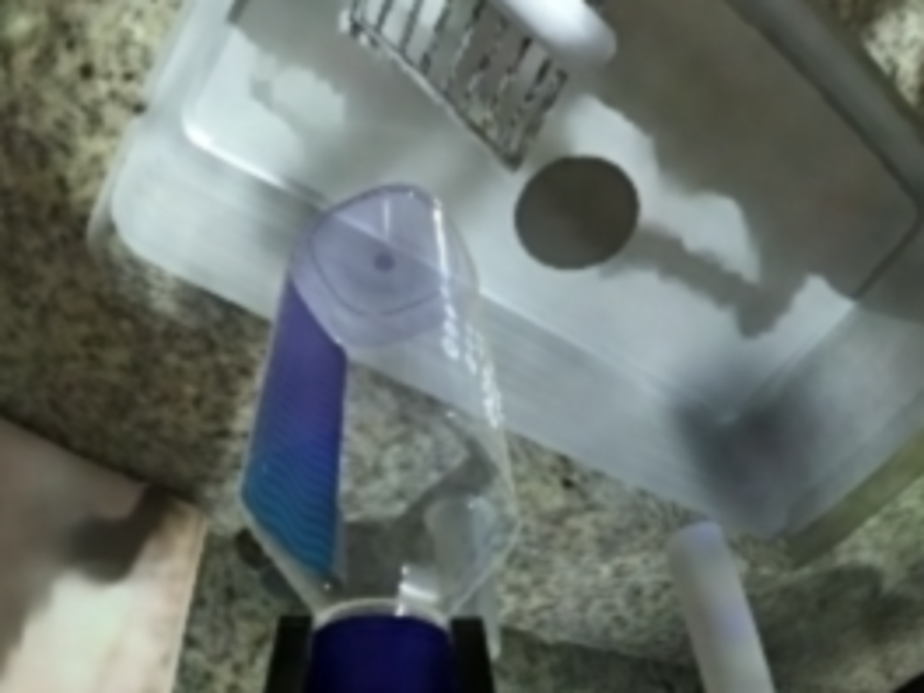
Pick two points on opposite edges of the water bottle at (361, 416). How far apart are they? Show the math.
True size ≈ 6.6 cm
Edges: (248, 437), (496, 392)
Size in the image = √((496 − 248)² + (437 − 392)²) = 252 px
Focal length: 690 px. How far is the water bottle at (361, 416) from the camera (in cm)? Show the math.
Depth = focal length × true size ÷ size in the image = 690 × 6.6 ÷ 252 = 18.1 cm
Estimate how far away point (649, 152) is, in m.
0.53
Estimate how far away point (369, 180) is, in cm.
55.2
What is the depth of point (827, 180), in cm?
53.8
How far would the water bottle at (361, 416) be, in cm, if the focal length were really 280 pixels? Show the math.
Depth = focal length × true size ÷ size in the image = 280 × 6.6 ÷ 252 = 7.3 cm
